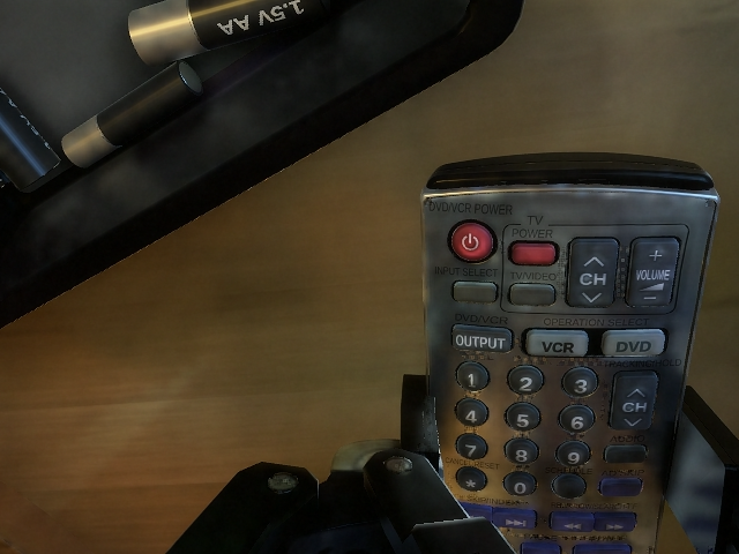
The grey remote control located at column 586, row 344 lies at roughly 5.4 inches from the camera.
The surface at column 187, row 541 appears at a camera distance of 4.0 inches.
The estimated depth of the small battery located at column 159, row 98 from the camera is 7.6 inches.
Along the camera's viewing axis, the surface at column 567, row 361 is 5.6 inches out.
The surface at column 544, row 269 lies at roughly 5.2 inches from the camera.
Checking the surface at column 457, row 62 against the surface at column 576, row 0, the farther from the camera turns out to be the surface at column 576, row 0.
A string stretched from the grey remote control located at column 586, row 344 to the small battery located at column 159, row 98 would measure 4.9 inches.
